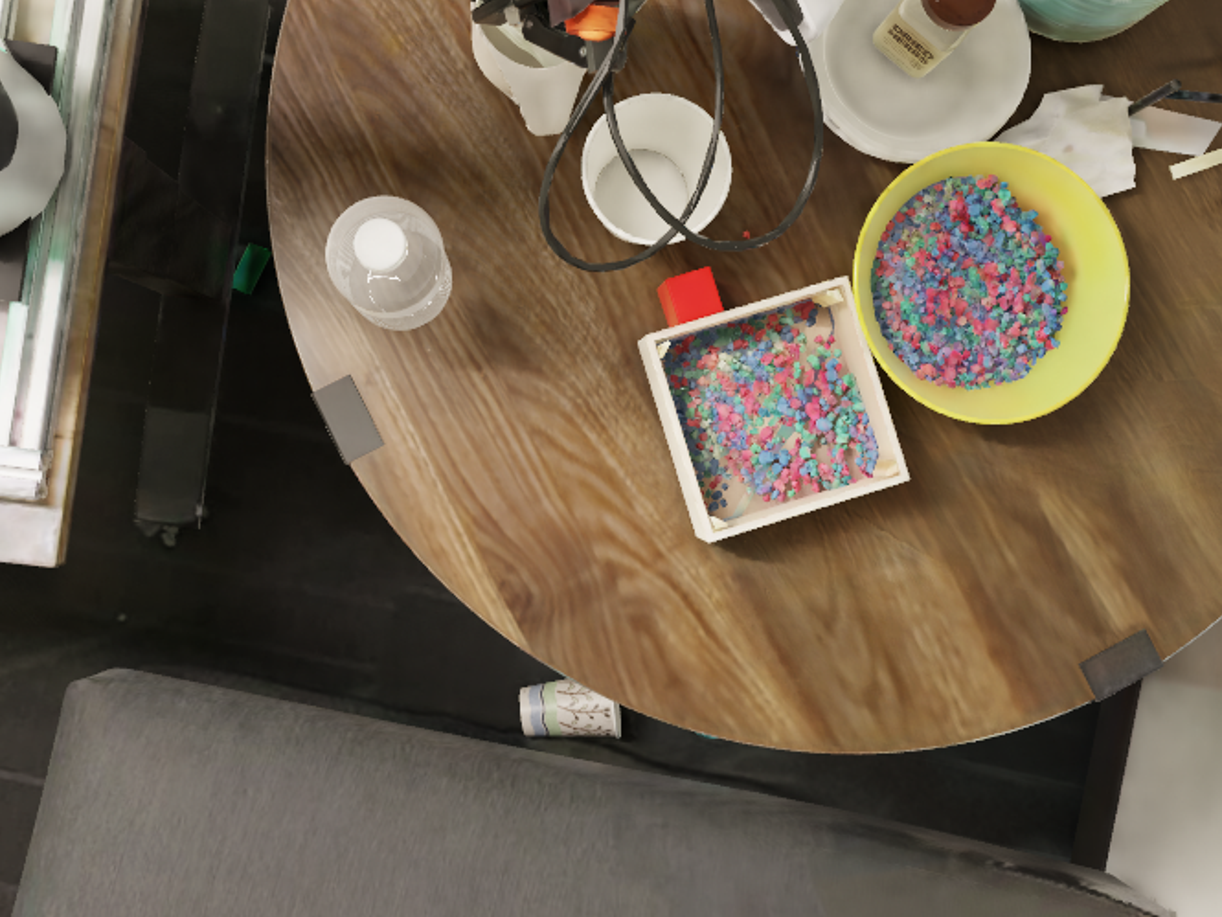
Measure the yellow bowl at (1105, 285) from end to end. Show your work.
Actual size: about 17.6 cm
Edge pixels: (891, 182), (1091, 383)
Size in the image = sqrt((1091 - 891)^2 + (383 - 182)^2) = 284 px
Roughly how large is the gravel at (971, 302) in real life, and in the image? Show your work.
Actual size: about 13.7 cm
Edge pixels: (950, 176), (985, 387)
Size in the image = sqrt((985 - 950)^2 + (387 - 176)^2) = 214 px
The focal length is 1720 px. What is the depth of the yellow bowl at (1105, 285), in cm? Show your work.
Depth = focal length * actual size / size in the image = 1720 * 17.6 / 284 = 106.6 cm
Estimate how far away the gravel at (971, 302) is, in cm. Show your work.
Depth = focal length * actual size / size in the image = 1720 * 13.7 / 214 = 110.1 cm
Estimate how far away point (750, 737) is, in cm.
110.1
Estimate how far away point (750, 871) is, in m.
1.745
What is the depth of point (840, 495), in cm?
105.2
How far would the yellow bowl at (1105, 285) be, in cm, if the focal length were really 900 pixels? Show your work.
Depth = focal length * actual size / size in the image = 900 * 17.6 / 284 = 55.8 cm
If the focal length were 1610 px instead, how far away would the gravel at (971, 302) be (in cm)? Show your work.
Depth = focal length * actual size / size in the image = 1610 * 13.7 / 214 = 103.1 cm
